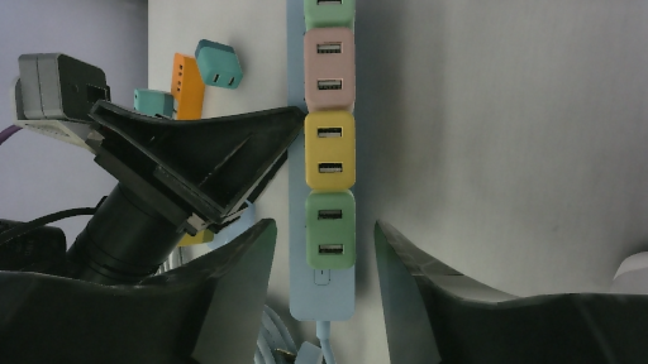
**Question:** Along the gripper's axis, how far is the teal cube plug seen at (213, 57) ahead of the jaws (millimetres)?
**Answer:** 234

**Question:** Tell me whether the teal cube plug seen at (213, 57) is left or right of the end effector.
**Answer:** left

**Question:** Would moving the gripper 20 millimetres in its pointing direction leave it still before the yellow cube plug seen at (327, 157)?
**Answer:** Yep

**Question:** how far to the pink cube plug seen at (337, 67) from the fingertips
(Unit: millimetres)
**Answer:** 75

**Question:** how far forward must the claw go to be level with point (557, 89)
(Unit: millimetres)
**Answer:** 42

**Question:** Point (430, 143), relative to the gripper: left side or right side?
**Answer:** right

**Question:** In gripper-forward terms, how far away is point (325, 205) from the tips (millimetres)?
**Answer:** 14

